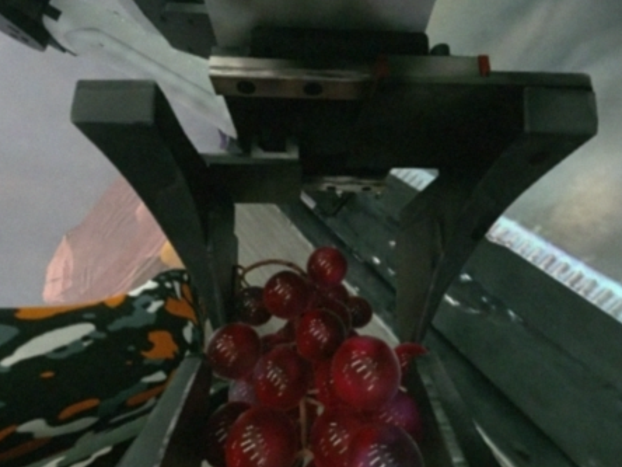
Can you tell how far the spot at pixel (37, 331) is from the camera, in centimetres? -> 17.5 cm
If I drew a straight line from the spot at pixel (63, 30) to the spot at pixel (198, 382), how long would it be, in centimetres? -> 35.4 cm
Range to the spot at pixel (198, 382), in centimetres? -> 9.0 cm
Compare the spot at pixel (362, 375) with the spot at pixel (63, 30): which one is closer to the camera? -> the spot at pixel (362, 375)
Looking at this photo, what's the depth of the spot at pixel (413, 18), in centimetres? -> 7.8 cm
